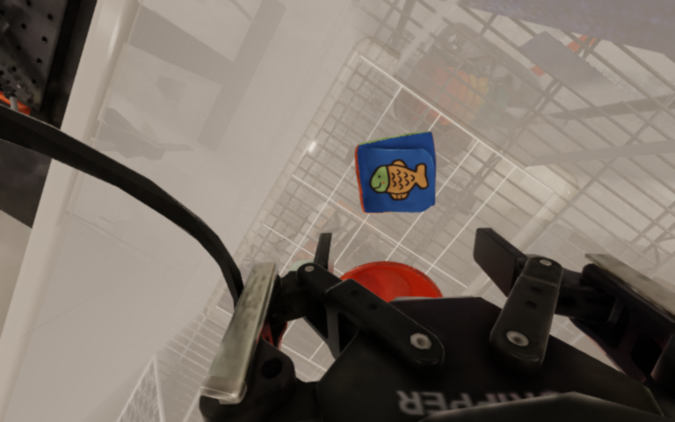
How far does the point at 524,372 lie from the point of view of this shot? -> 6.4 cm.
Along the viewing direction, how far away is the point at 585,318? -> 10.3 cm.
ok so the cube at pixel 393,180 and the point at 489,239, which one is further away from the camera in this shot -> The cube at pixel 393,180.
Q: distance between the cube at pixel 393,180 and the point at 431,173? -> 3.6 cm.
